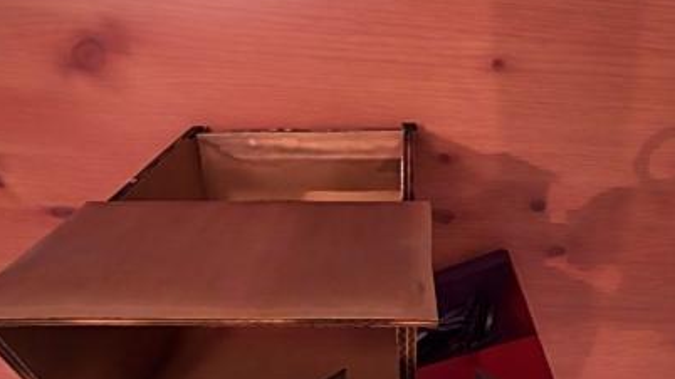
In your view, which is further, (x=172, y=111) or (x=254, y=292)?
(x=172, y=111)

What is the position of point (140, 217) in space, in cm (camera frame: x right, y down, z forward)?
(-8.3, 1.5, 19.1)

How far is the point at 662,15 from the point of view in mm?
225

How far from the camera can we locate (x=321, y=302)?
0.433 feet

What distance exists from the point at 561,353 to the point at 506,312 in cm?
12.6

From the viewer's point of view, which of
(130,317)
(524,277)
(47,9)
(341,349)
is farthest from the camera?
(524,277)

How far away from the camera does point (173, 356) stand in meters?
0.239

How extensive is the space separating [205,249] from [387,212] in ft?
0.245

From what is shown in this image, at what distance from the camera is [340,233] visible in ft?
0.540

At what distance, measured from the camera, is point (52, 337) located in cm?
17.3

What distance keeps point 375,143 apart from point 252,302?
16.3 centimetres

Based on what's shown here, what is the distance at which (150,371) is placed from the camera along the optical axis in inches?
8.94

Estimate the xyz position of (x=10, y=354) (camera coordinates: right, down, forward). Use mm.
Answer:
(-115, 61, 158)

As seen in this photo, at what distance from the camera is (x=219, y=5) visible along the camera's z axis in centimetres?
26.2

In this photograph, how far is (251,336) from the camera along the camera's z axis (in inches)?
9.66

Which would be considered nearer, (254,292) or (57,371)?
(254,292)

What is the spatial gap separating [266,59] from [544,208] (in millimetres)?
225
